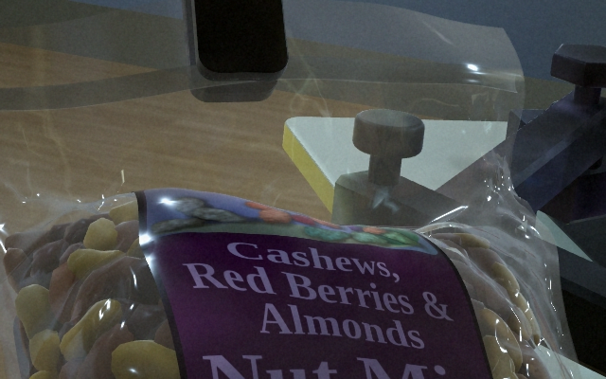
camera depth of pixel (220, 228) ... 18 inches
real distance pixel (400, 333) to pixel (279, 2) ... 4 inches
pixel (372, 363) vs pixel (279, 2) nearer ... pixel (372, 363)
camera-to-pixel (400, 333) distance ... 18 inches
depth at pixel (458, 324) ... 18 inches
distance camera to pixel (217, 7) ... 20 inches
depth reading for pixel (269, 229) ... 18 inches
